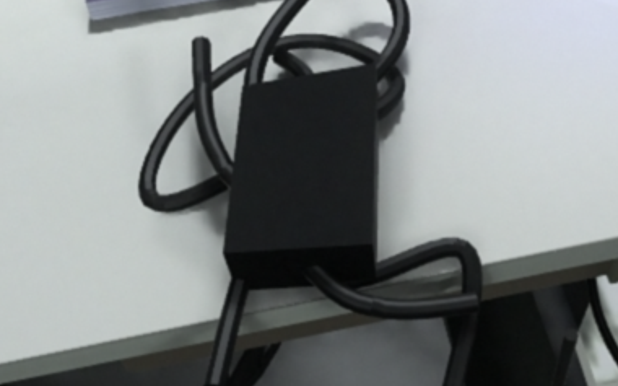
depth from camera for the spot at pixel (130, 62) About 0.435 m.
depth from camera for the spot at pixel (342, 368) About 0.732 m.
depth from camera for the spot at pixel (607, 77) About 0.398 m.
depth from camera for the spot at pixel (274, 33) About 0.395 m.
